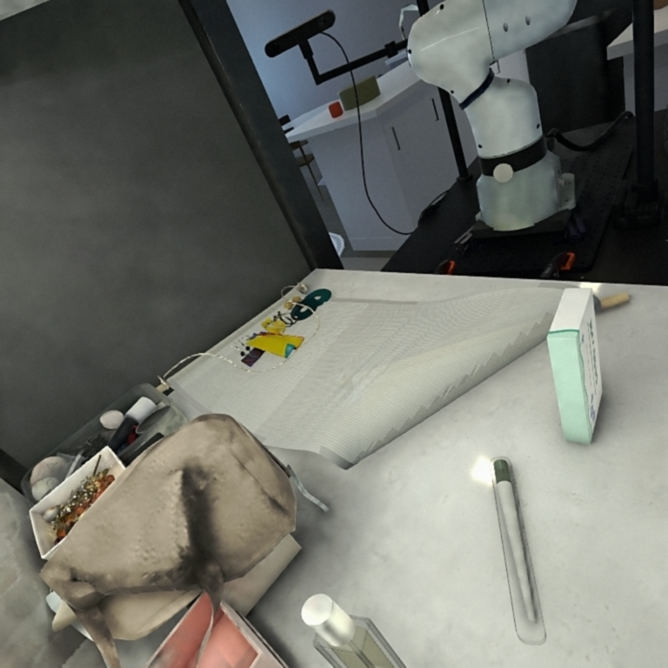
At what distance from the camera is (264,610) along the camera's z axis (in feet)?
1.219

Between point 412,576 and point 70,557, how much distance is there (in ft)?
0.842

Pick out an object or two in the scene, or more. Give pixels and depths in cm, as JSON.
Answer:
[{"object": "translucent sheet", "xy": [351, 391], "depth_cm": 48.9}, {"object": "taupe bag", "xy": [153, 556], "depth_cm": 30.6}, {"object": "thermometer", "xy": [513, 548], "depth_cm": 32.1}]

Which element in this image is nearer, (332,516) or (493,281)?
(332,516)

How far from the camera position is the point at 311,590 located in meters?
0.369

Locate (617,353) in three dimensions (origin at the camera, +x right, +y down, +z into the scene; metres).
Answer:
(0.288, 0.020, 0.438)

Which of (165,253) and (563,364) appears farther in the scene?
(165,253)

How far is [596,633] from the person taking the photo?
0.897 ft

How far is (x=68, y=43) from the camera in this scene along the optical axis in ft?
1.918

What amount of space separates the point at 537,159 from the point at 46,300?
32.40 inches

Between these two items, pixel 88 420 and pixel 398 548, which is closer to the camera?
pixel 398 548

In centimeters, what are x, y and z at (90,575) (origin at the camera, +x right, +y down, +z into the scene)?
(-17.2, 17.0, 30.3)

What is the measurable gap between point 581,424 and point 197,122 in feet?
2.337

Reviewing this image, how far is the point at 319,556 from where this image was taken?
1.283 ft

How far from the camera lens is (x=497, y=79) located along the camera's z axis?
2.366 feet

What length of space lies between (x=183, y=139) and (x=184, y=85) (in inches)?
3.29

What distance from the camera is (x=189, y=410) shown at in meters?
0.675

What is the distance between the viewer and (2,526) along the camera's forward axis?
454 mm
